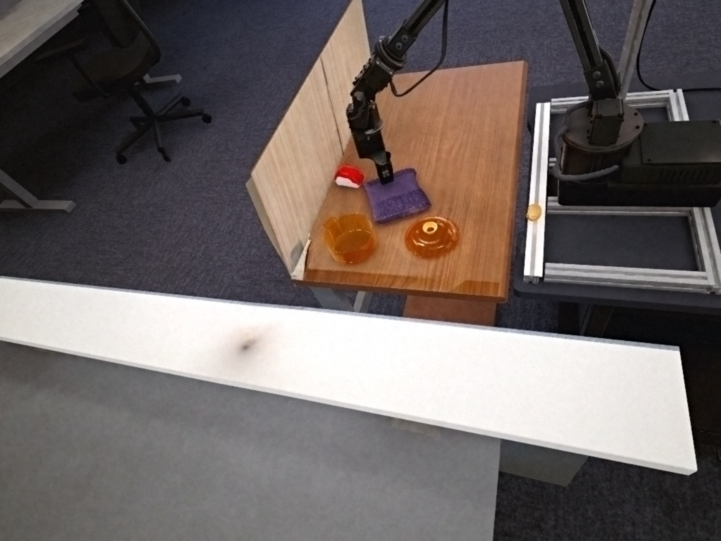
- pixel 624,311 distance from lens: 570 millimetres
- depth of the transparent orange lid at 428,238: 649 millimetres
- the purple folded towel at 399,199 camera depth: 713 millimetres
